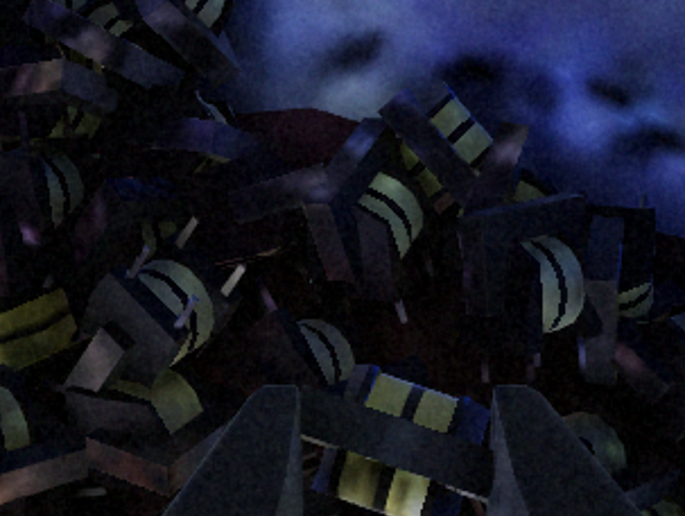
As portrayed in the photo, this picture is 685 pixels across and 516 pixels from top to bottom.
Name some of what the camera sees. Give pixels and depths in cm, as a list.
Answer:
- coil (385, 440): 11.4 cm

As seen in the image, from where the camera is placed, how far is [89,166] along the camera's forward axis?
171mm

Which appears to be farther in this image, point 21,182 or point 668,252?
point 668,252

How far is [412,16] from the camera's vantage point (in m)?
0.18

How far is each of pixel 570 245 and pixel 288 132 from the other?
0.130ft

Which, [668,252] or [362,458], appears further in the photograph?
[668,252]

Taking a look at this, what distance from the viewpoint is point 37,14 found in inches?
6.69

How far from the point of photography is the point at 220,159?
0.554 feet

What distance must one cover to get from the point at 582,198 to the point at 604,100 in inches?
0.84

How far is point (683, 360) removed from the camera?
0.17 meters

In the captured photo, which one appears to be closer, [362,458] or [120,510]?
[362,458]

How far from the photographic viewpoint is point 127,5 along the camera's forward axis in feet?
0.56

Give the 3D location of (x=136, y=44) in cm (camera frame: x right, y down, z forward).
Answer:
(-2.2, -2.3, 16.9)

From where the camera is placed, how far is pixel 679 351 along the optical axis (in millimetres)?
168

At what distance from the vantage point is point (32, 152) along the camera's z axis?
0.537 feet

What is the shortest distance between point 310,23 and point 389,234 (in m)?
0.03

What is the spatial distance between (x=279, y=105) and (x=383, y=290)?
32 millimetres

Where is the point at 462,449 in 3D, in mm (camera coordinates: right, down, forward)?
(9, 14, 114)
